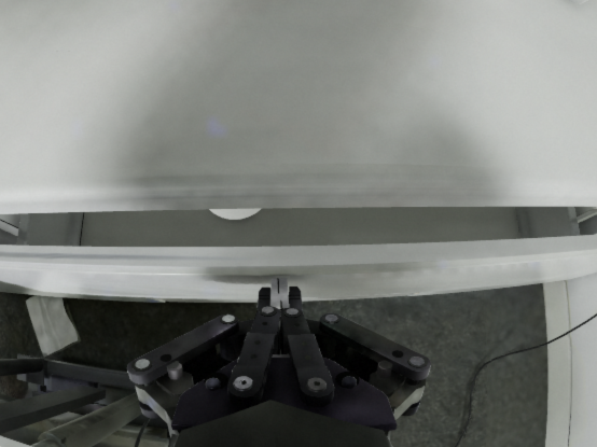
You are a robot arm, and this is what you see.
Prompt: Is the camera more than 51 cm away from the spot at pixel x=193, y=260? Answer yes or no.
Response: No

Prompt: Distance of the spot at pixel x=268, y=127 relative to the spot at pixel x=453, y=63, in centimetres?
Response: Approximately 11.0 cm

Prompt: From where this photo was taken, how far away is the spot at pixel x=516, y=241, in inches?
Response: Approximately 9.0 in

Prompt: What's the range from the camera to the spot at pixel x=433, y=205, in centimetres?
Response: Approximately 17.3 cm

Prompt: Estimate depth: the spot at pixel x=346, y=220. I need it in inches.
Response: Approximately 14.1 in

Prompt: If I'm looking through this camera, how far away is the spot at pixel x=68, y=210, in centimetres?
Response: Approximately 15.8 cm

